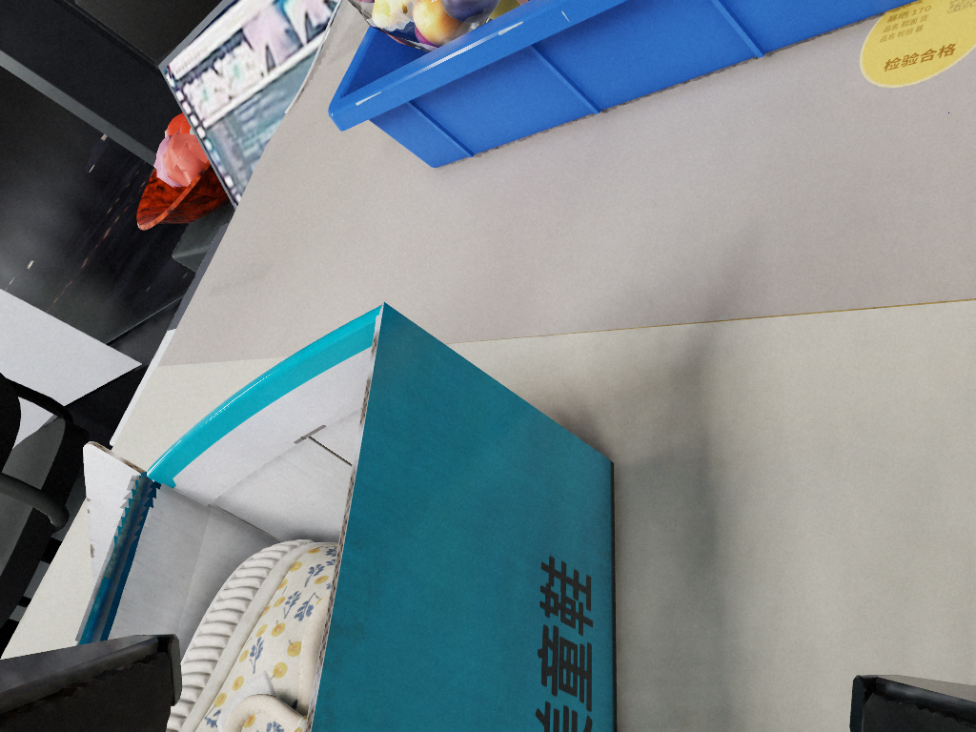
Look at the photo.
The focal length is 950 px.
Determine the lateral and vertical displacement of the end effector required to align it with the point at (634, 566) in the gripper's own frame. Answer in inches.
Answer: Right 1.5 inches, down 3.4 inches.
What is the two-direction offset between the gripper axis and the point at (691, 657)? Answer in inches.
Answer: Right 1.9 inches, down 3.7 inches.
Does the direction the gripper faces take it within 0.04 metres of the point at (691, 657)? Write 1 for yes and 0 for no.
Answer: 0
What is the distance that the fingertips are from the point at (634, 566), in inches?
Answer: Roughly 8.0 inches.
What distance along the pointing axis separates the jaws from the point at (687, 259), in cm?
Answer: Roughly 25.6 centimetres.
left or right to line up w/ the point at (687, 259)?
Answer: Right.
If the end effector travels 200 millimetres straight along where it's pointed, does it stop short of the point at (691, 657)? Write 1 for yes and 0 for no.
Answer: 0
